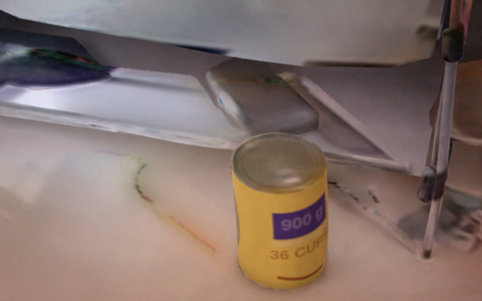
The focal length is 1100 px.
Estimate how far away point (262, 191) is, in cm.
107.9
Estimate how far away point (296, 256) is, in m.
1.12
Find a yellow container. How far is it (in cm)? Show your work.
Location: (273, 211)
Opposite edges: (277, 132), (284, 290)
Size in pixels = sqrt((284 - 277)^2 + (290 - 132)^2) = 158 px
True size ≈ 16.4 cm
Distance from the camera = focal length * true size / size in pixels = 1100 * 16.4 / 158 = 114.2 cm
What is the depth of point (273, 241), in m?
1.11
